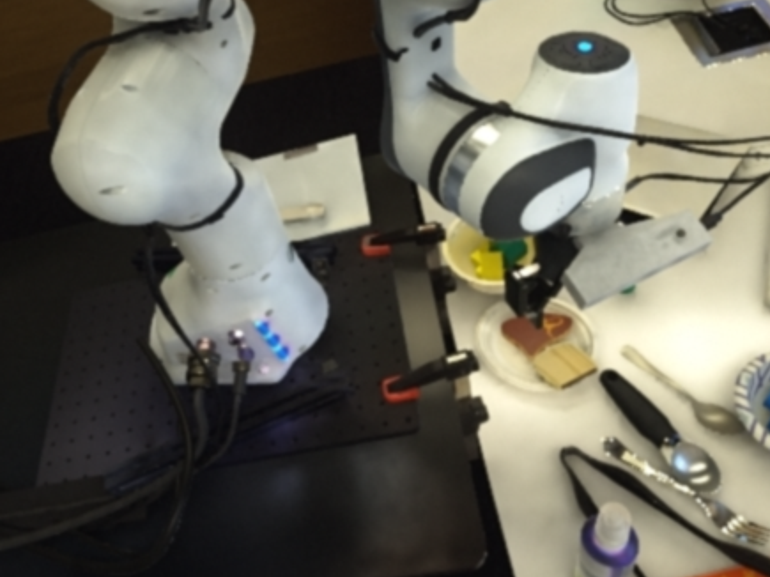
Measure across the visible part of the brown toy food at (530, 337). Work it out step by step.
Actual span ~ 8.3 cm
Edges: (506, 341), (569, 333)
Span in pixels = sqrt((569 - 506)**2 + (341 - 333)**2) = 64 px
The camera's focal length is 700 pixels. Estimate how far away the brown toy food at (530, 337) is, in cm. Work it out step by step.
Depth = focal length * actual span / span in pixels = 700 * 8.3 / 64 = 90.8 cm
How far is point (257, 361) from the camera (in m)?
0.80
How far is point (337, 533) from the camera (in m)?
0.71
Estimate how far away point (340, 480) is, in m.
0.75
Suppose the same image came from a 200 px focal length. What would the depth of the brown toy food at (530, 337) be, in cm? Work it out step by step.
Depth = focal length * actual span / span in pixels = 200 * 8.3 / 64 = 25.9 cm
